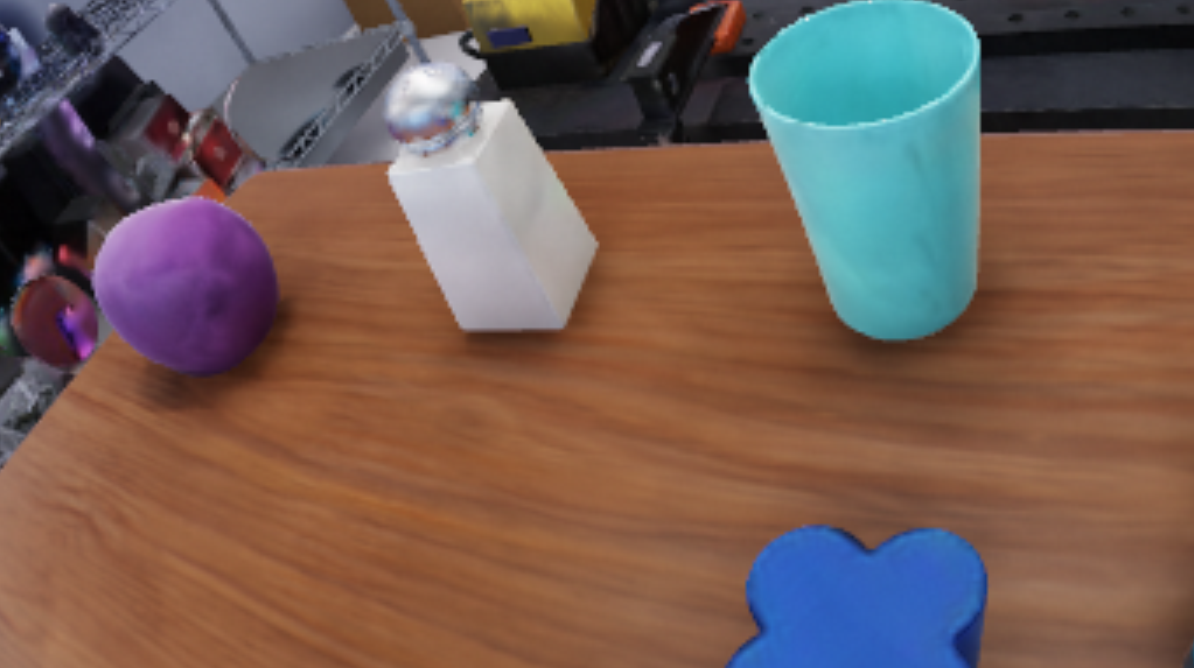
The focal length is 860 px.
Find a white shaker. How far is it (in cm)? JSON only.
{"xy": [495, 204], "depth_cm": 21.8}
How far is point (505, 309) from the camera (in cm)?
24.1
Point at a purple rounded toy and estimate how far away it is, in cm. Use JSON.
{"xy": [208, 281], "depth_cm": 27.2}
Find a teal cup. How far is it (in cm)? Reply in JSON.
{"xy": [873, 197], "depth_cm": 15.4}
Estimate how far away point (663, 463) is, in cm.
19.0
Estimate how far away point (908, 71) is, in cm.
17.7
